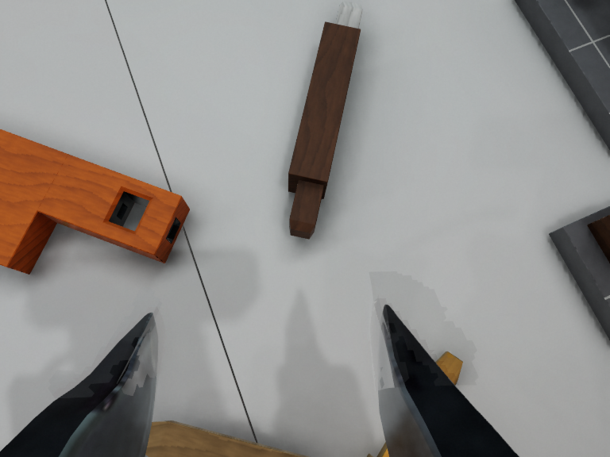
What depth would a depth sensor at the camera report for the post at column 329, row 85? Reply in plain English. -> The distance between the camera and the post at column 329, row 85 comes out to 0.188m.
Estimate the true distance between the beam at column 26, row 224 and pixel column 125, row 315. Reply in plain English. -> The real-world distance between the beam at column 26, row 224 and pixel column 125, row 315 is approximately 0.048m.
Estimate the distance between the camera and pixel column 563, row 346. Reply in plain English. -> The distance between the camera and pixel column 563, row 346 comes out to 0.185m.
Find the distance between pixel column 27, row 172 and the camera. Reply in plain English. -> Pixel column 27, row 172 appears at a camera distance of 0.178m.
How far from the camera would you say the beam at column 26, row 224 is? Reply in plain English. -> Relative to the camera, the beam at column 26, row 224 sits at a depth of 0.173m.
